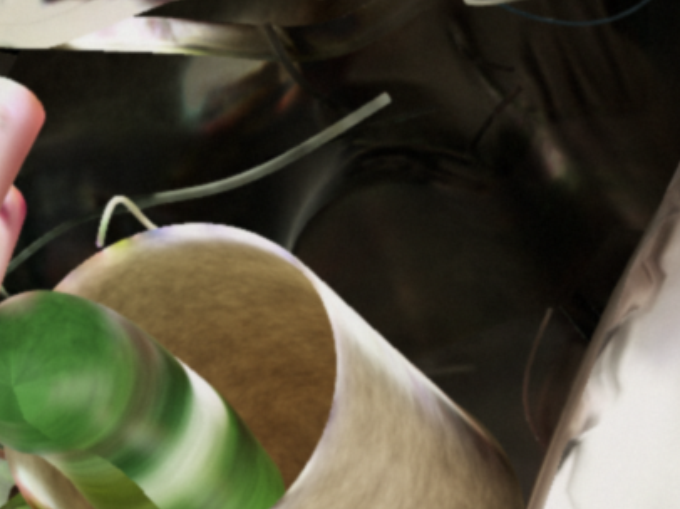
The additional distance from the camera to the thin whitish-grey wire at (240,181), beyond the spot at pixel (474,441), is 25.4 cm.
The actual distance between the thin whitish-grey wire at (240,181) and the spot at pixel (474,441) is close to 27.5 cm.
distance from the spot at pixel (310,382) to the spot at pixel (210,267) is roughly 10.4 cm
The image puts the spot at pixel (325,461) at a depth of 75.7 cm.
